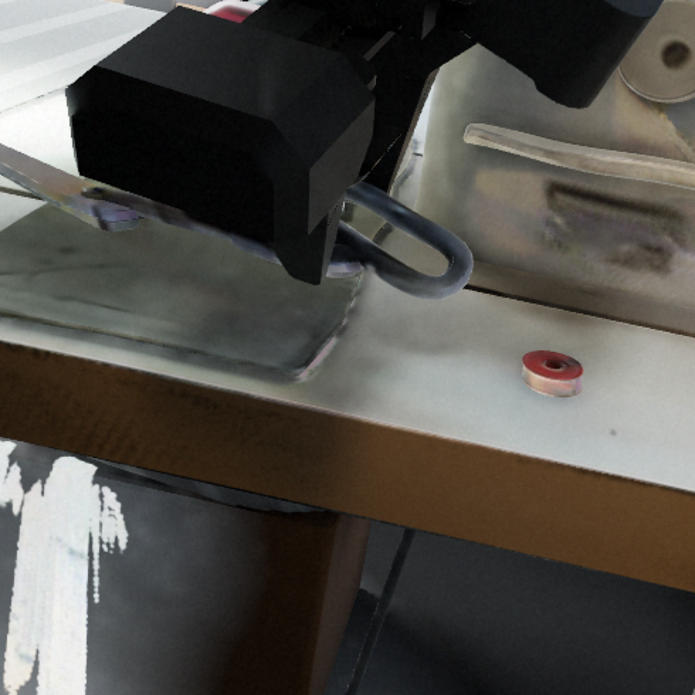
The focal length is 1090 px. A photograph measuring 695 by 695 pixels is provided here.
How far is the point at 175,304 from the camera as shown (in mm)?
368

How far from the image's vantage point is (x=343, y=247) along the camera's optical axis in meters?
0.35

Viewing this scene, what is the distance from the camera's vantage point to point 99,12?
0.80m

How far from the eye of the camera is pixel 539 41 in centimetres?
25.7

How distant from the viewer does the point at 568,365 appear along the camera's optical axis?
35.7cm

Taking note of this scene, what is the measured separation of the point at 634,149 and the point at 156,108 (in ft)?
0.80

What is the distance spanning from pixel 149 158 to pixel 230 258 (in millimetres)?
169

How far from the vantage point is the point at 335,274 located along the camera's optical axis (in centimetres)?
34.6

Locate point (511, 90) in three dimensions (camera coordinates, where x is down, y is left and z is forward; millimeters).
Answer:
(-103, -65, 423)

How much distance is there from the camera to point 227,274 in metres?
0.40

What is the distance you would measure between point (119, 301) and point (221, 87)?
0.14m

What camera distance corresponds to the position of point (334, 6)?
273 mm

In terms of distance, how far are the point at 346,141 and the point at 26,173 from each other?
168mm

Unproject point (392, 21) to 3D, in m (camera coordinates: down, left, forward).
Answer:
(-0.082, -0.011, 0.267)
